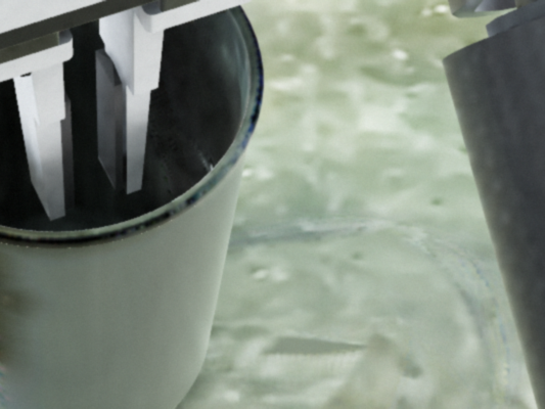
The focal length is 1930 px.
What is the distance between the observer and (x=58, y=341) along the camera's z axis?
501 mm

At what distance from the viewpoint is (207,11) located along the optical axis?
1.433 feet

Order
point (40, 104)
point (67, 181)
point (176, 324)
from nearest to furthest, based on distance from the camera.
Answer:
1. point (40, 104)
2. point (67, 181)
3. point (176, 324)

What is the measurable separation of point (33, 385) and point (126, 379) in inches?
1.00

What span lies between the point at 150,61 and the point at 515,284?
0.218 metres

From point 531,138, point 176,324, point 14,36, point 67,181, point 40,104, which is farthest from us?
point 176,324

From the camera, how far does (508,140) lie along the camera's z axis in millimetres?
244

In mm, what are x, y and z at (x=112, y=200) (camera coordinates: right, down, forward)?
(-50, -1, 601)

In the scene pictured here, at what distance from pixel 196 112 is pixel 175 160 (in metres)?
0.029

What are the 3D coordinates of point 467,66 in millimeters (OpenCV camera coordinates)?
(25, -18, 249)

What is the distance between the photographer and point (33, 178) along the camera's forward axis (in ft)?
1.634

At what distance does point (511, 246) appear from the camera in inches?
9.82

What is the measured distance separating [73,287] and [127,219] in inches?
5.12

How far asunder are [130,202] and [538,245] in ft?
1.192

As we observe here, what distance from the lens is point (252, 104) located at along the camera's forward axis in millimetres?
480

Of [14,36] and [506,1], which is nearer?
[506,1]

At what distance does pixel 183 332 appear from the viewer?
20.86 inches

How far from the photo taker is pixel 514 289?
0.252 m

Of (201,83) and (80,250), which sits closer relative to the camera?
(80,250)

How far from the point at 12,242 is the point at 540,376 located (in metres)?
0.226

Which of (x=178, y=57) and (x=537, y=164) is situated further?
(x=178, y=57)

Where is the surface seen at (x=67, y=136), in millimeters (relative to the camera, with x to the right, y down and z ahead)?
(-50, -17, 472)

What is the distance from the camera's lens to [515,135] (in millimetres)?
244
